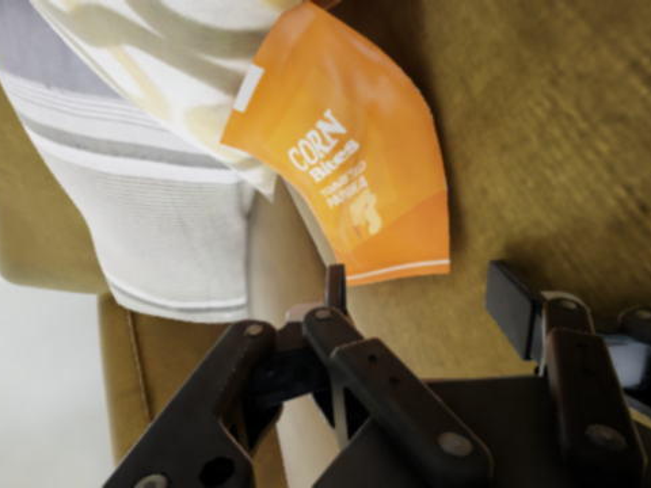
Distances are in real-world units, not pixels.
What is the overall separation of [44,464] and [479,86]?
1.383m

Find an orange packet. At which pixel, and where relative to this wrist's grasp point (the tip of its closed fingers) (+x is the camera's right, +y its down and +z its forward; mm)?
(332, 157), offset (-31, -61, 56)

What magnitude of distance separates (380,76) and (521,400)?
0.142m

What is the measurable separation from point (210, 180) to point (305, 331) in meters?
0.460

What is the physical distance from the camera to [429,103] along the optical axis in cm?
18.5

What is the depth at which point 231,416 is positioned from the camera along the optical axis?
0.090 metres

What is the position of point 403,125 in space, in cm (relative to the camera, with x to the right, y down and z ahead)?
(3.5, -5.3, 18.8)

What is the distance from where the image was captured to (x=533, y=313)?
12.5cm

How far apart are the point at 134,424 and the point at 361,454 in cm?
87.8

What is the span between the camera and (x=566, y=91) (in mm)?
123

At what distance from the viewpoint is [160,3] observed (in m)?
0.183

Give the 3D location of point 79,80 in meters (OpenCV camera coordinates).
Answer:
(-0.253, -0.169, 0.459)

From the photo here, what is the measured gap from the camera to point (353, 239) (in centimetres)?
24.6

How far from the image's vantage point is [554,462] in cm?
7.0

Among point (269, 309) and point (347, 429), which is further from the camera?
point (269, 309)

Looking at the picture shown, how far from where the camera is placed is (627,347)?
4.30 inches

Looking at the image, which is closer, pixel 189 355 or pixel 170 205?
pixel 170 205

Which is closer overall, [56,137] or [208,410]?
[208,410]
